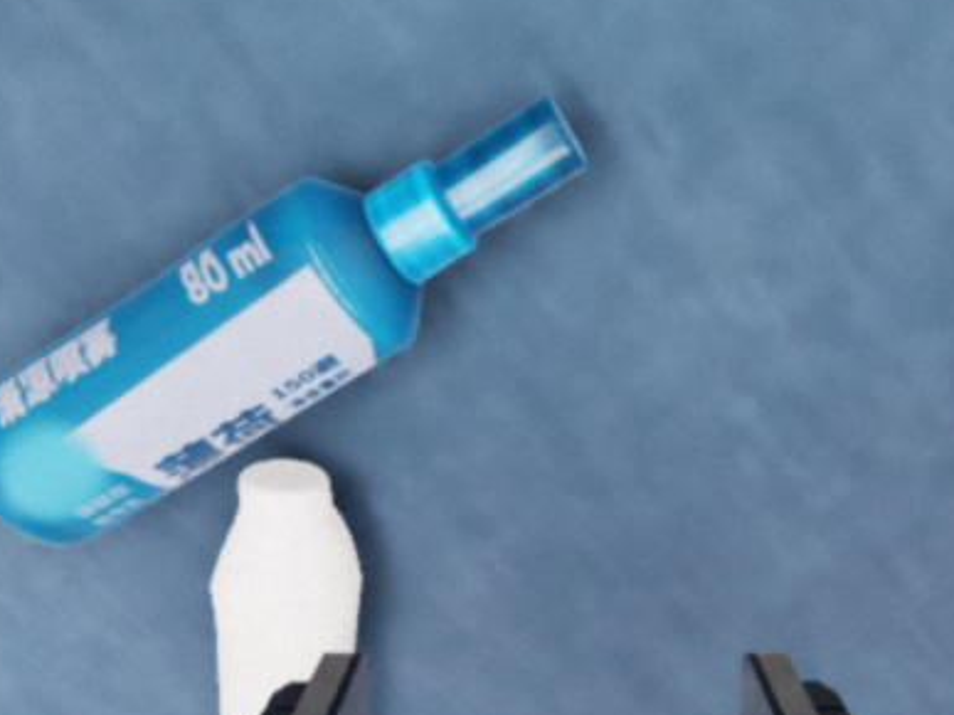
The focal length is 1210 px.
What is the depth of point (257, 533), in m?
0.301
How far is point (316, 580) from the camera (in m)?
0.306
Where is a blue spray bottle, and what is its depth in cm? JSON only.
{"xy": [35, 469], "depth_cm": 27.8}
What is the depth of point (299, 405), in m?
0.282
